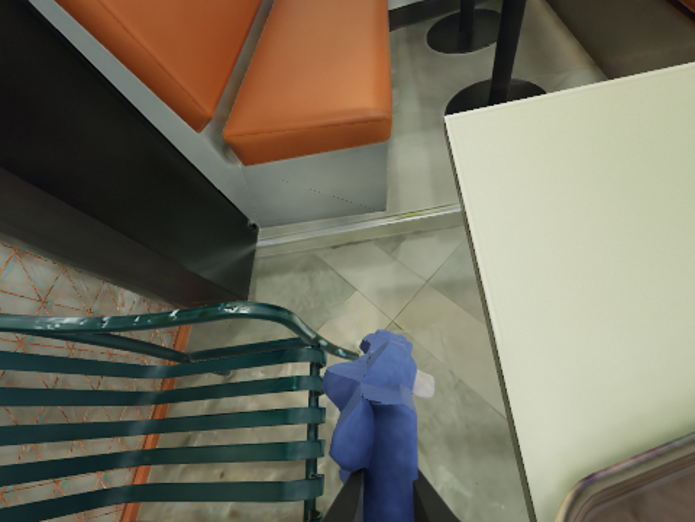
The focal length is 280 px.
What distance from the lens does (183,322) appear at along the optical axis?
56.8cm

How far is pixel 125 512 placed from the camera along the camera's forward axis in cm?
98.8

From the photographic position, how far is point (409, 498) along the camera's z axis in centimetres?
8.3

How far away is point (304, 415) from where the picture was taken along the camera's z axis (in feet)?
1.944

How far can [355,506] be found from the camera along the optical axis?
0.071 metres

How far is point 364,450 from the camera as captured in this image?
91 millimetres

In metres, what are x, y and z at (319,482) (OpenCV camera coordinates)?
(-0.046, 0.439, 0.552)

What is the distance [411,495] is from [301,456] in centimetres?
58.0

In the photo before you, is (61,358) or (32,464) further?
(61,358)

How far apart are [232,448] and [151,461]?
0.694ft

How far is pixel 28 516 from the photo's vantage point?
1.821 ft

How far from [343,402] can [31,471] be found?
802 millimetres

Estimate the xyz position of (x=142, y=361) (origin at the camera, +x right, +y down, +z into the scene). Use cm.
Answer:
(-72.8, 38.1, 111.4)

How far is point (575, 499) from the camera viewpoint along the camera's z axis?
0.536ft

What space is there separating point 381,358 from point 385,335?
0.118 meters

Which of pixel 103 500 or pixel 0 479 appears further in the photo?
pixel 103 500

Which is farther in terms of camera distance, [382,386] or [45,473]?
[45,473]
